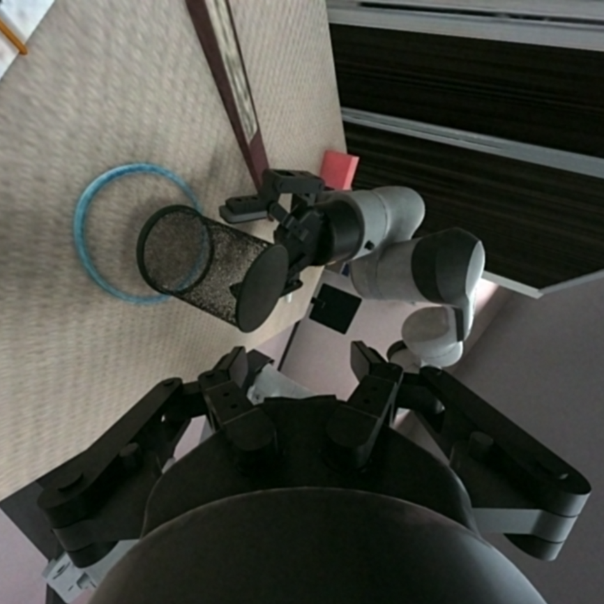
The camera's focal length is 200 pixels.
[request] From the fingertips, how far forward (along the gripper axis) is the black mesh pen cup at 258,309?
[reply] approximately 4 cm
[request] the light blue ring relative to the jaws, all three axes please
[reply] 14 cm to the left, 12 cm up and 3 cm forward
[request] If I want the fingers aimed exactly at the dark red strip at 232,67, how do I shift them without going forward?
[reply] 6 cm to the left and 24 cm up
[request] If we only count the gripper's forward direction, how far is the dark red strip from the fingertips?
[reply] approximately 11 cm
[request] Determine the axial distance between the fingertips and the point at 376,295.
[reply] approximately 21 cm
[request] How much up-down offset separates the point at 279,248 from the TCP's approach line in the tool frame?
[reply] 8 cm up
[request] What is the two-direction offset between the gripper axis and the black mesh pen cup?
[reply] 4 cm to the left and 3 cm up
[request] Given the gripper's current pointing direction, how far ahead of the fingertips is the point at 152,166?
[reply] approximately 6 cm
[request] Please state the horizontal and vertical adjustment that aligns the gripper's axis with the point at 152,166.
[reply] 12 cm to the left and 14 cm up
